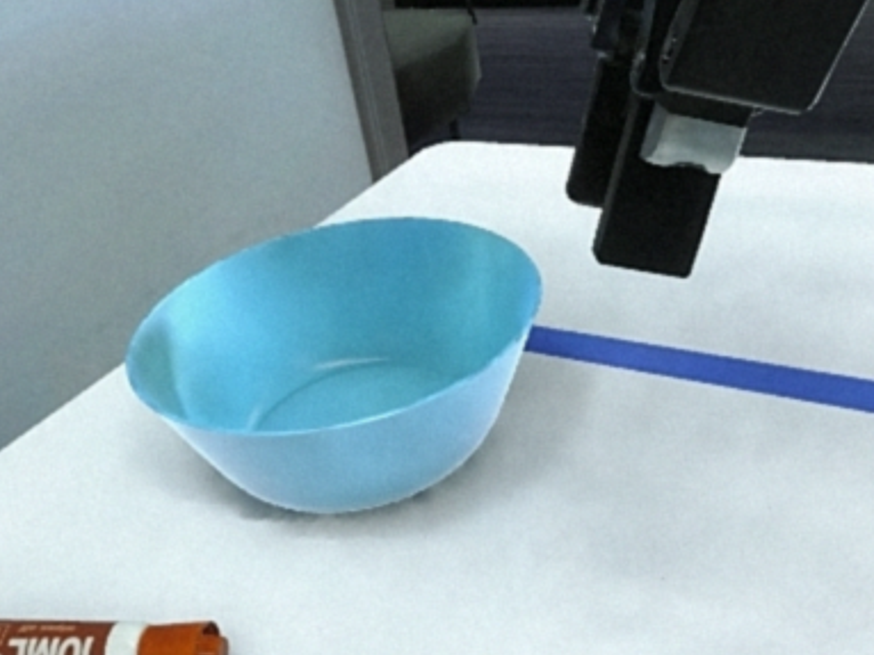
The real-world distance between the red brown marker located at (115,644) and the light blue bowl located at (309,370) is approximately 7 in.
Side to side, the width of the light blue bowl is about 6 in.
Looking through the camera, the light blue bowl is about 20 in away.
